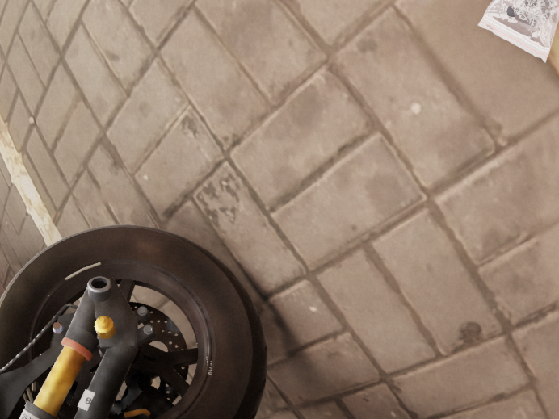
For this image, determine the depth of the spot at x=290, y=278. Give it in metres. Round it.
approximately 0.57 m
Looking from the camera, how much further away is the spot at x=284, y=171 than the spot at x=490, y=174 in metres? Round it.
approximately 0.12 m
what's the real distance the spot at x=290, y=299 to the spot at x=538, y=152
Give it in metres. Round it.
approximately 0.39 m
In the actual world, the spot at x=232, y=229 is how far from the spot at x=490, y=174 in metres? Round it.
approximately 0.37 m
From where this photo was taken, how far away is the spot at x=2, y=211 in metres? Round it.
approximately 1.03 m
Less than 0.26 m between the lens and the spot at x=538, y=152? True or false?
false
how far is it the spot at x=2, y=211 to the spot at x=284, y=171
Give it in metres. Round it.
approximately 0.99 m
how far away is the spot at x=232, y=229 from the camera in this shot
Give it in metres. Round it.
approximately 0.60 m
